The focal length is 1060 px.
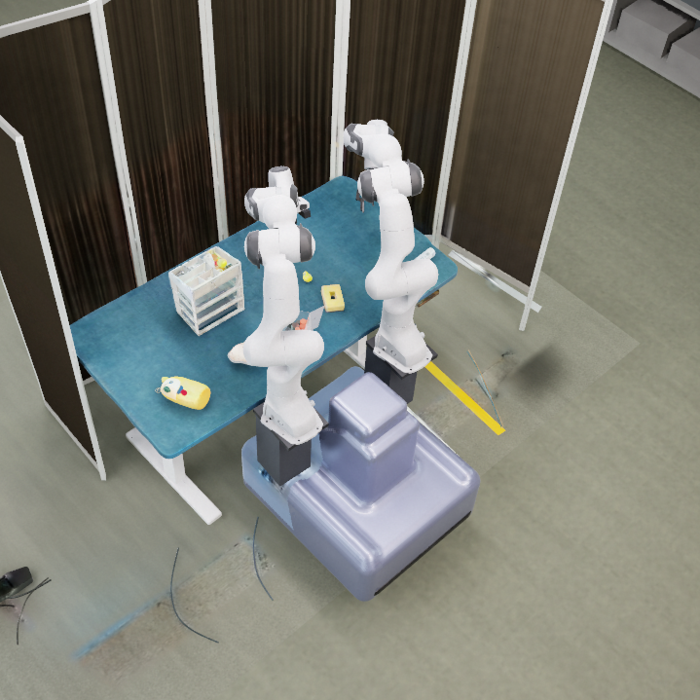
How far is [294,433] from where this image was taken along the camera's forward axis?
3543mm

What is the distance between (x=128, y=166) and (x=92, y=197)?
174 mm

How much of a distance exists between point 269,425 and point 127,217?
3.559 feet

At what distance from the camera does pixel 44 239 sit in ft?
10.605

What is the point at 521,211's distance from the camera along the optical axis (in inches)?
174.47

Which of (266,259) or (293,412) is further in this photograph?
(293,412)

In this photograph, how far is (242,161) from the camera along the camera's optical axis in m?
4.410

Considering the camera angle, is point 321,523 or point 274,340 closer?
point 274,340

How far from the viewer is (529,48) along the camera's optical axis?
3.893m

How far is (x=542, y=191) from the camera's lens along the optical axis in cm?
428.3

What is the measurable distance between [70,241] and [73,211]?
140mm

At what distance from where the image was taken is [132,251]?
13.846 ft

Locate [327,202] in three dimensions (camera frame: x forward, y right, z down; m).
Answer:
(4.313, -0.091, -0.602)

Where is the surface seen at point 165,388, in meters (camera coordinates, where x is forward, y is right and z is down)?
(3.598, -0.627, 0.132)

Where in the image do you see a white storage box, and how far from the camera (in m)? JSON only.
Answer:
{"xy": [198, 288], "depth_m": 3.670}

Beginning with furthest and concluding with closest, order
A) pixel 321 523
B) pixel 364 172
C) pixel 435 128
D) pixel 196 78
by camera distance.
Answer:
pixel 435 128, pixel 196 78, pixel 321 523, pixel 364 172

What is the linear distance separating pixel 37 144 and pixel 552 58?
185.6 cm

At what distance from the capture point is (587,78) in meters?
3.801
